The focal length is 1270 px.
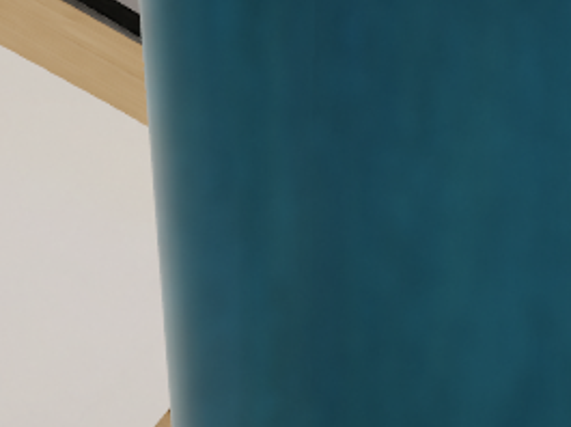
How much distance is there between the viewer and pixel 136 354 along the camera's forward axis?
0.395 m

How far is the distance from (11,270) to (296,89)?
33.1cm

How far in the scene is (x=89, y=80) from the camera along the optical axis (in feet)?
1.933

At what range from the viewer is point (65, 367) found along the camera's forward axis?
0.372m

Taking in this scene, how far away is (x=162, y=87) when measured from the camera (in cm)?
10.4

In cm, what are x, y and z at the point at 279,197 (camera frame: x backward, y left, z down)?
(-9.3, 0.0, -0.1)

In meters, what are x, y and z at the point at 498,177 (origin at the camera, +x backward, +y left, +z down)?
(-0.085, -0.014, -0.002)

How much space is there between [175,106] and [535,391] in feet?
0.117

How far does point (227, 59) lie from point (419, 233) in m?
0.019

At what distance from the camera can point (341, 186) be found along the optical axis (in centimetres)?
9.0

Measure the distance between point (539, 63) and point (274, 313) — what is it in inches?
1.11

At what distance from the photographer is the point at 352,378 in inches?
3.72

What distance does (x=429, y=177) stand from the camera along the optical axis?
0.086 metres

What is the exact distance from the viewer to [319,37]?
0.285 feet

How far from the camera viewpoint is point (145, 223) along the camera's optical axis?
48.0 centimetres

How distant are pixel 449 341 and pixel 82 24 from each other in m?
0.584

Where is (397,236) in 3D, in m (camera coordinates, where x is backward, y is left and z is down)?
(-0.089, -0.008, 0.002)
